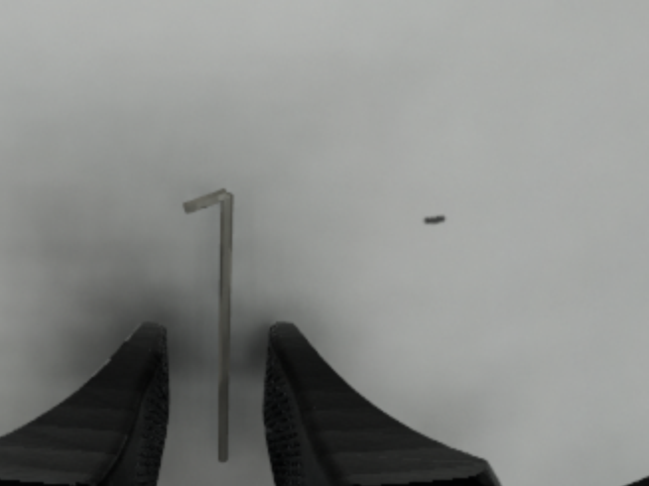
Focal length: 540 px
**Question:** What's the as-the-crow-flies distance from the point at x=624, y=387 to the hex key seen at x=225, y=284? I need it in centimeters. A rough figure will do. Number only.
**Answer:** 14

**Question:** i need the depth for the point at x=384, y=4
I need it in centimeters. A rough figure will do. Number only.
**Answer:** 10

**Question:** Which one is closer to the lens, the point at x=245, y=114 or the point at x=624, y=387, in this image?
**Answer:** point at x=245, y=114

